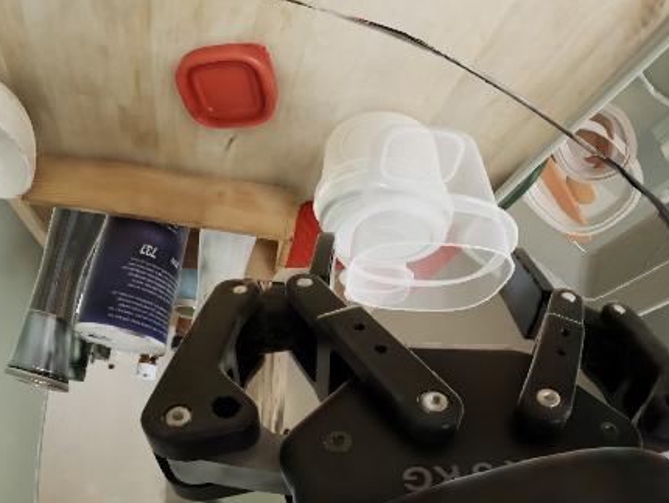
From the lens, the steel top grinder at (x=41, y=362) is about 25.6 cm away.
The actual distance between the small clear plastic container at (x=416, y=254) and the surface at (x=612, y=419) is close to 12.4 cm.
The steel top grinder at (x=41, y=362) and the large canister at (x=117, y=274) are 10.3 cm apart.
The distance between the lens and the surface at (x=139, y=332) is 28.1 cm.
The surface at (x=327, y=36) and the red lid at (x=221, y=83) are 7.8 cm apart.
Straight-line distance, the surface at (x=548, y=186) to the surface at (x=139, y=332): 41.0 cm.
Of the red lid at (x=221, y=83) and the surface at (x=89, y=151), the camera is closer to the red lid at (x=221, y=83).
